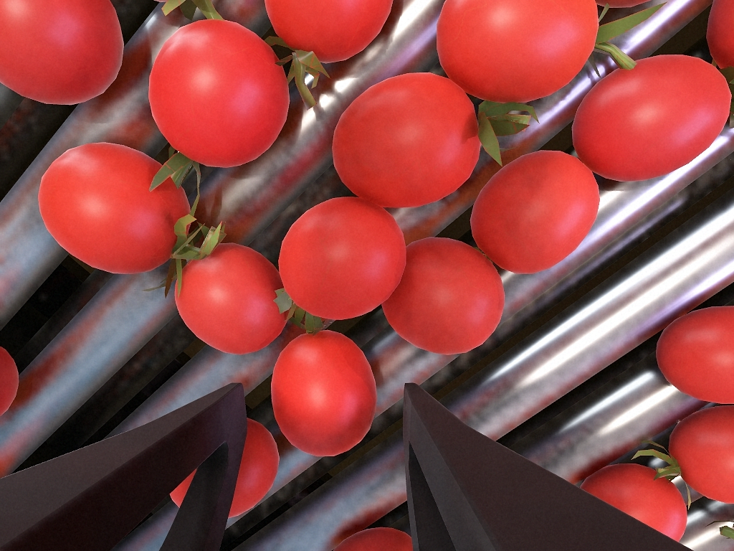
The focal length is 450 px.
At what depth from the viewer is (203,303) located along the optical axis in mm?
97

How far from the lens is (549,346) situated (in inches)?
5.01

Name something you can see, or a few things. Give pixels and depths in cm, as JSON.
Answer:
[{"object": "loose red cherry tomatoes", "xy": [337, 242], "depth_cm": 8.7}, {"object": "cherry tomato", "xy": [342, 388], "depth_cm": 10.5}]

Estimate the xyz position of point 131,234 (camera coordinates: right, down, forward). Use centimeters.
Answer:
(-4.7, -0.8, 9.0)

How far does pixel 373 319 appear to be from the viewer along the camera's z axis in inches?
7.74

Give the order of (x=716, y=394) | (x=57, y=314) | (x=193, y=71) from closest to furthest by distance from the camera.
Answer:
(x=193, y=71)
(x=716, y=394)
(x=57, y=314)

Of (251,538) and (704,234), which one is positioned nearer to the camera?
(704,234)

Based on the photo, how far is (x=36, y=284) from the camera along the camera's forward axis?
12.4 cm

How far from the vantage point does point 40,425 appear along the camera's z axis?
13.3 centimetres

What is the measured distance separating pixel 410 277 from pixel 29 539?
7.3cm

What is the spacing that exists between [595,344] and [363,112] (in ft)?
0.289

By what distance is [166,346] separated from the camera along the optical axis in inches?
7.73

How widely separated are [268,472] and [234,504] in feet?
0.036

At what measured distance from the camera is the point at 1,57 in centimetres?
7.8

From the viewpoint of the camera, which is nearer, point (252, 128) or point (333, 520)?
point (252, 128)

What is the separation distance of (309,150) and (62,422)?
116mm

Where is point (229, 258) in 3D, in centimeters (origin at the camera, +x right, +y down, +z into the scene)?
(-3.1, -0.4, 10.0)

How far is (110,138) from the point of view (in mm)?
103
